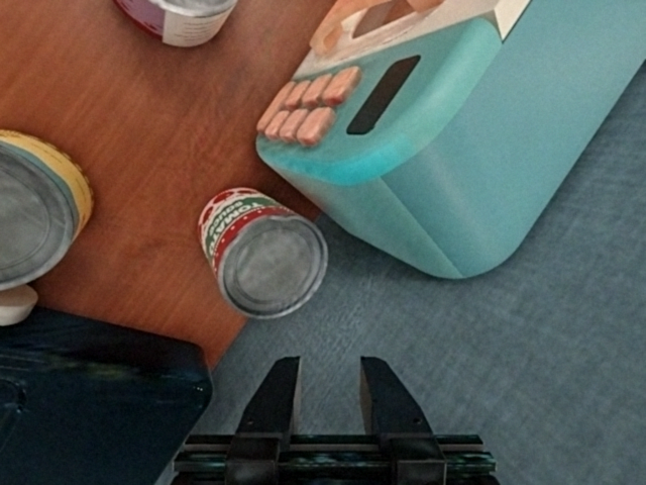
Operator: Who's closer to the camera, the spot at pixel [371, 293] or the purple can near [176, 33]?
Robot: the purple can near [176, 33]
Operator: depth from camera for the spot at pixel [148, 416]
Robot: 18.3 cm
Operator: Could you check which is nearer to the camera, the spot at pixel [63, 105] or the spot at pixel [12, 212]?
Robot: the spot at pixel [12, 212]
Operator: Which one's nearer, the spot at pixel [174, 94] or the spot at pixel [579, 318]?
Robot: the spot at pixel [579, 318]
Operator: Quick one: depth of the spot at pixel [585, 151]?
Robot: 14.3 cm
